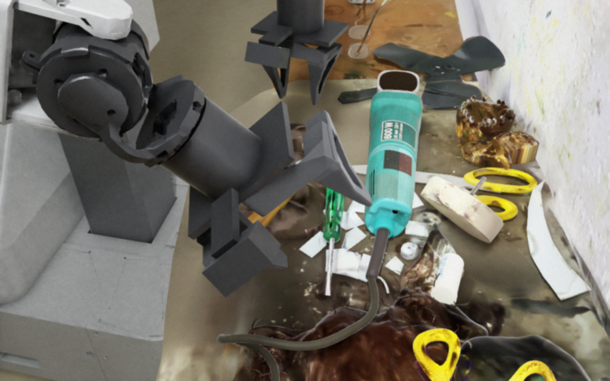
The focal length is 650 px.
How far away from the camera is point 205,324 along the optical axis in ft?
2.427

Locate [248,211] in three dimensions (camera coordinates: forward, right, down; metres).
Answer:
(0.840, -0.073, 0.027)

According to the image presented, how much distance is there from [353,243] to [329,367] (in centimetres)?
21.0

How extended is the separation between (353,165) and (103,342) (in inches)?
18.78

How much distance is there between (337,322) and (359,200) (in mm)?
235

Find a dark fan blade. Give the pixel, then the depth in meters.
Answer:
(450, 81), 1.085 meters

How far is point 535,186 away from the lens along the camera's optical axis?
865 millimetres

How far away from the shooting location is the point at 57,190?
108.8 centimetres

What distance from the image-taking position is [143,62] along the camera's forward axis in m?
0.397

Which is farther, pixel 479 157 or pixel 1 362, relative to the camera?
pixel 1 362

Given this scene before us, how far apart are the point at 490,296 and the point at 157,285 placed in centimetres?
54.5

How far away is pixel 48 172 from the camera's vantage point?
3.524ft

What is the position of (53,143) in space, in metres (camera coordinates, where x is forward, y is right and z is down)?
(1.092, -0.424, -0.080)

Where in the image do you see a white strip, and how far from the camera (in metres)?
(567,278), 0.753 metres

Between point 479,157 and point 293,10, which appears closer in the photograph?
point 293,10

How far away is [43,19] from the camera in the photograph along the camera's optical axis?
43.1cm

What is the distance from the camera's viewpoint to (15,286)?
102.0 centimetres

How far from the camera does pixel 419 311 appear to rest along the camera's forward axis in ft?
2.283

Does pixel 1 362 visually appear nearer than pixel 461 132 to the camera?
No

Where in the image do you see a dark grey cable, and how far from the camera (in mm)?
(375, 260), 761 mm
